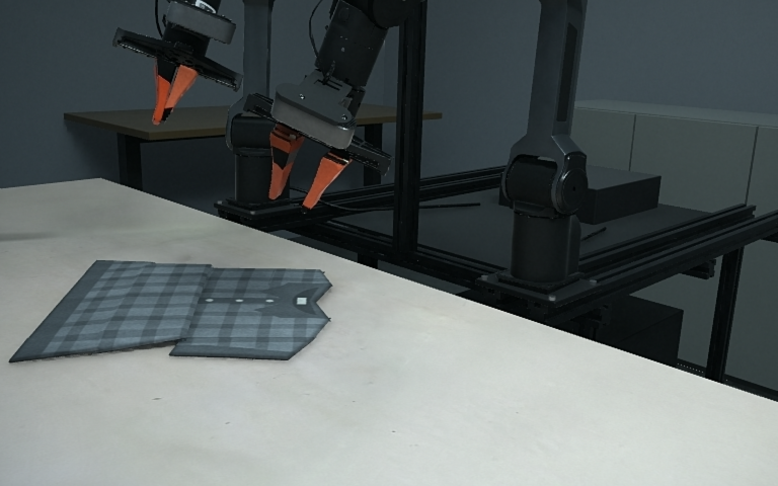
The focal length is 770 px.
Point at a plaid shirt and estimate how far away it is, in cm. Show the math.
Location: (168, 314)
Endpoints: (51, 311), (320, 309)
Span in pixels = sqrt((320 - 51)**2 + (311 - 309)**2) = 269 px
Actual span ~ 30.9 cm
Depth = focal length * actual span / span in pixels = 770 * 30.9 / 269 = 88.4 cm
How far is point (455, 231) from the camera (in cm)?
138.3
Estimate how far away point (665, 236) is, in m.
1.29
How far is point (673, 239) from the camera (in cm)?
132.9
